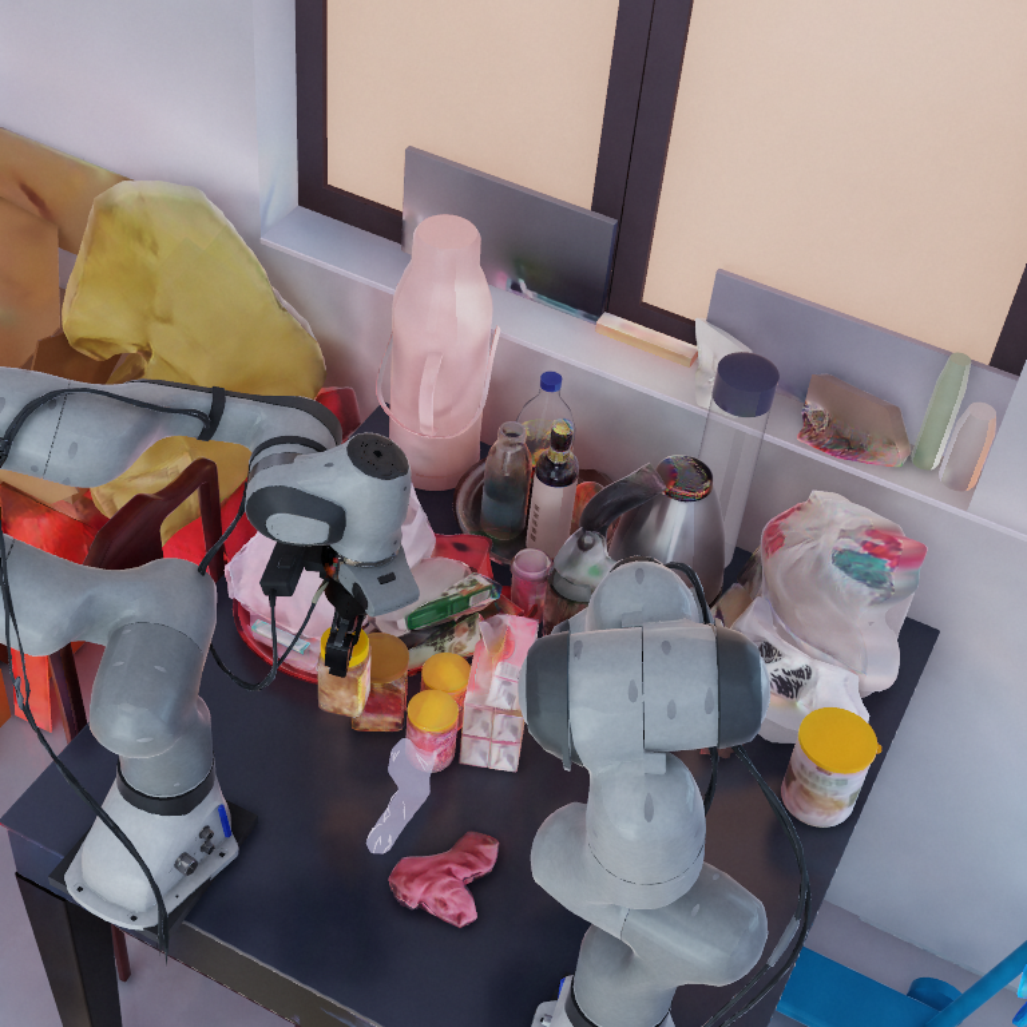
Does the glass bottle @ (x=514, y=500) stretch wider than 0.028 m?
Answer:
Yes.
Compute the depth of the yellow lid jar @ (x=355, y=694) in camera coordinates. Round it. Reply in plain English.
Answer:
I'd say 2.0 m.
